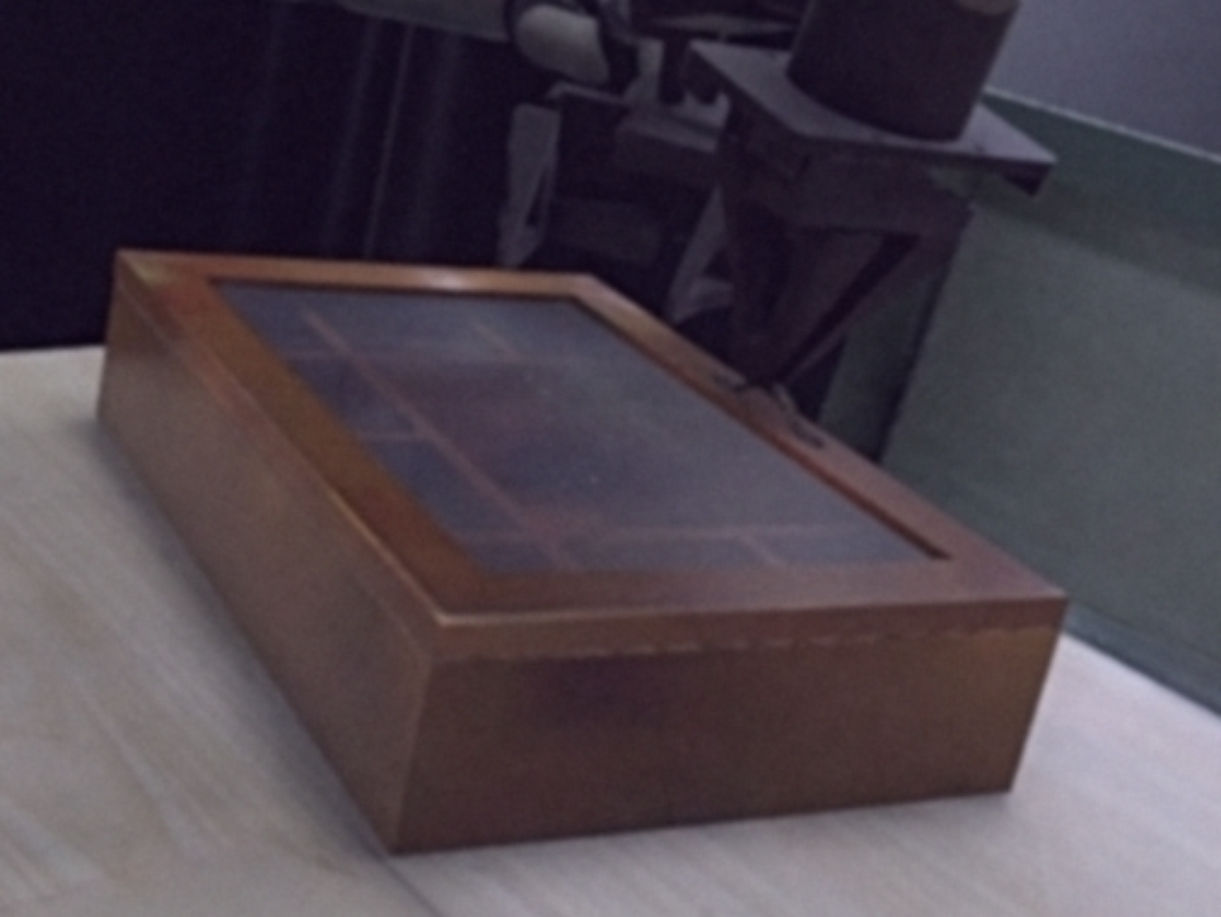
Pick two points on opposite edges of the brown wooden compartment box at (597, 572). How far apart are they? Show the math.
Physical size ≈ 24.5 cm
Endpoints: (186, 550), (1071, 598)
Size in pixels = √((1071 − 186)² + (598 − 550)²) = 886 px
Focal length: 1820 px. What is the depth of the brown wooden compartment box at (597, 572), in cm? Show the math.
Depth = focal length × physical size / size in pixels = 1820 × 24.5 / 886 = 50.3 cm
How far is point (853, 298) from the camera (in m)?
0.56
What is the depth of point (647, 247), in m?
0.82
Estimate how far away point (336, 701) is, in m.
0.45
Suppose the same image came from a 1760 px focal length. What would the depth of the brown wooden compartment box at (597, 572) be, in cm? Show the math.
Depth = focal length × physical size / size in pixels = 1760 × 24.5 / 886 = 48.7 cm
